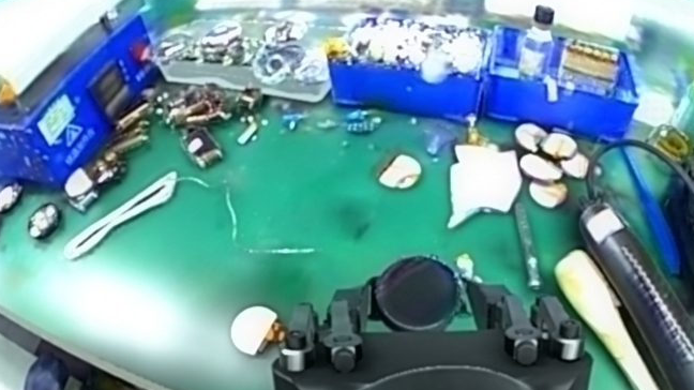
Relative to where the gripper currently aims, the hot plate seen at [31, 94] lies 14.3 inches to the left and 5.7 inches up.
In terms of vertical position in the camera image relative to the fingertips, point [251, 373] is further down.
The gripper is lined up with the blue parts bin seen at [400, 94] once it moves 0.3 inches to the left and 5.0 inches up.
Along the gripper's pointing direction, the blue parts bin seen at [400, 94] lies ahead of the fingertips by 7.4 inches.
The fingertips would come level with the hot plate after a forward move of 3.9 inches.
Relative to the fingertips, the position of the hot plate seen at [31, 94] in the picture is higher.
